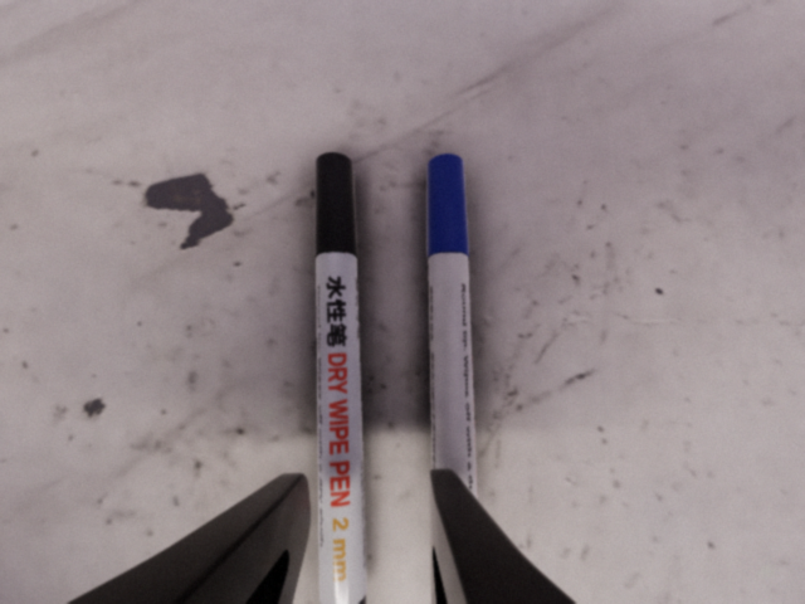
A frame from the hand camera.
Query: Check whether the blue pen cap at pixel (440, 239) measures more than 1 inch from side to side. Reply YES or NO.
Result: NO
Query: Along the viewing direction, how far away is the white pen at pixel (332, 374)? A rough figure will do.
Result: 4 inches
